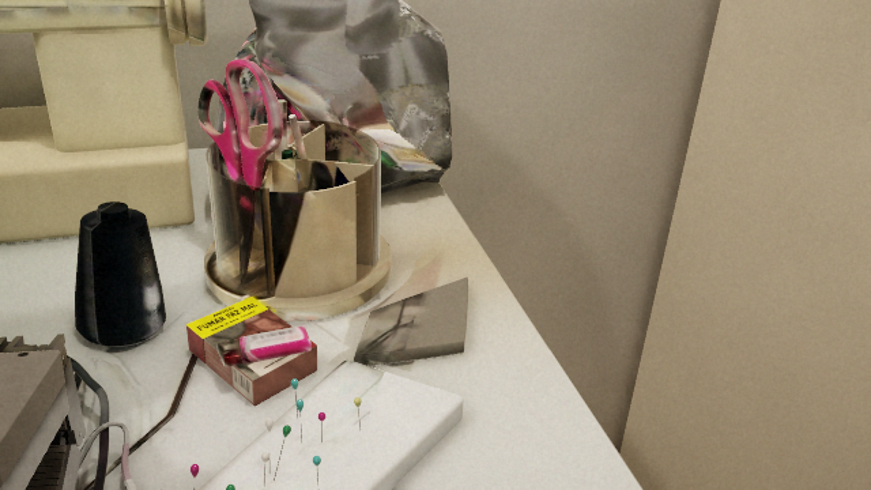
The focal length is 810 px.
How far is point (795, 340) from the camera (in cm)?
86.8
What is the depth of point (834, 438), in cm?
82.8
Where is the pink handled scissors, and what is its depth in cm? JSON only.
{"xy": [248, 170], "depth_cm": 67.6}
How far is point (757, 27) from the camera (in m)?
0.87
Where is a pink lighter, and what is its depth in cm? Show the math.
Position in the image: (230, 350)
Edge pixels: (219, 355), (308, 337)
Apparent size = sqrt((308 - 219)**2 + (355 - 337)**2) = 91 px
Physical size ~ 6.6 cm
Distance = focal length * physical size / apparent size = 810 * 6.6 / 91 = 58.7 cm
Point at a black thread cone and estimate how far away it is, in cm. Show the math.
Position in the image: (114, 298)
Edge pixels: (120, 203), (120, 345)
Apparent size = 345 - 203 = 142 px
Physical size ~ 11.2 cm
Distance = focal length * physical size / apparent size = 810 * 11.2 / 142 = 63.9 cm
